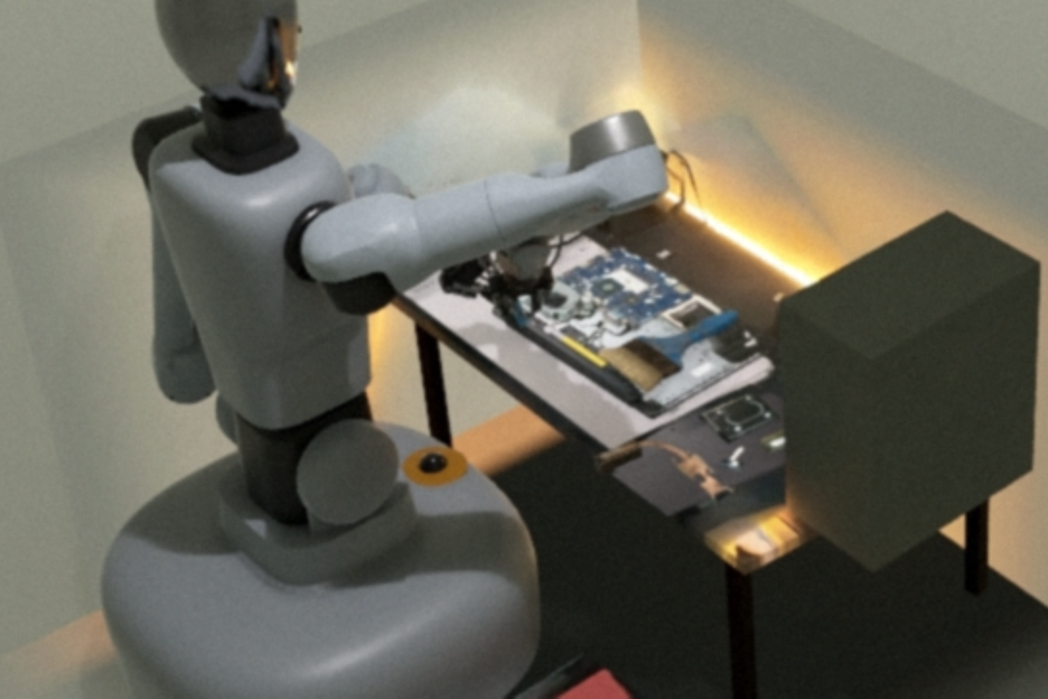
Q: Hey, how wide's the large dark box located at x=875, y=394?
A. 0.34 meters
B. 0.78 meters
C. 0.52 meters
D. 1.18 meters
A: A
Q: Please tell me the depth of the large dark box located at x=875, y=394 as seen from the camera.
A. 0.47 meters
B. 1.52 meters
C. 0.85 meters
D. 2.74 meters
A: D
